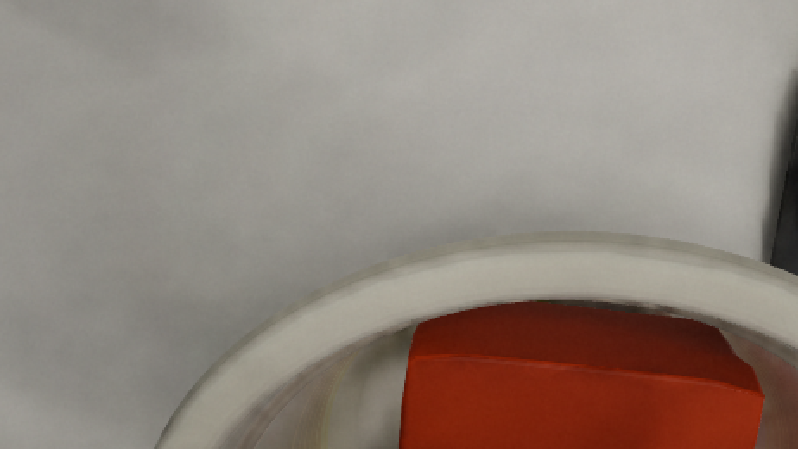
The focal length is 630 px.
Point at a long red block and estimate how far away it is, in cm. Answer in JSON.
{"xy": [570, 370], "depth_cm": 10.1}
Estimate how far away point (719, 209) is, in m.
0.144
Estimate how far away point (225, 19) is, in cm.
12.8
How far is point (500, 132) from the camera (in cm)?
13.7
